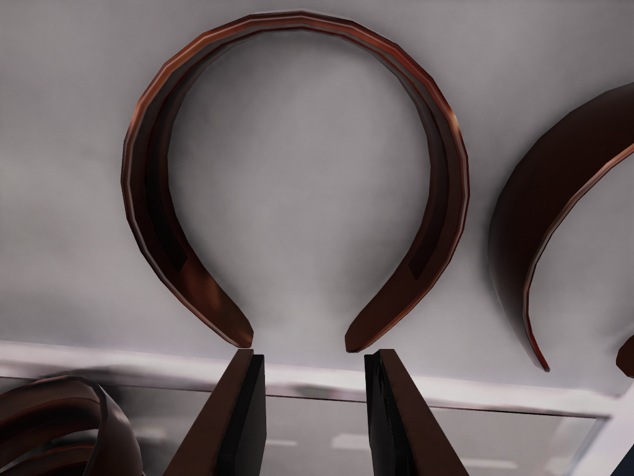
what depth is the headband seen at (148, 185) at
(A) 0.143 m
(B) 0.643 m
(C) 0.304 m
(D) 0.068 m
A
From the camera's viewpoint, is the surface at (337, 116) closer in than the surface at (506, 434)?
(A) No
(B) Yes
B
What is the true 3D distance from the headband seen at (148, 185) to the surface at (197, 128)?
(A) 0.035 m
(B) 0.064 m
(C) 0.010 m
(D) 0.019 m
A
Between the surface at (517, 105) and the surface at (324, 71), how far is it?
(A) 0.086 m
(B) 0.177 m
A
Guess how far the surface at (324, 71) is from the lens.
(A) 0.151 m
(B) 0.070 m
A
Which sits further from the lens, the surface at (197, 128) or the surface at (444, 410)?
(A) the surface at (444, 410)
(B) the surface at (197, 128)
A
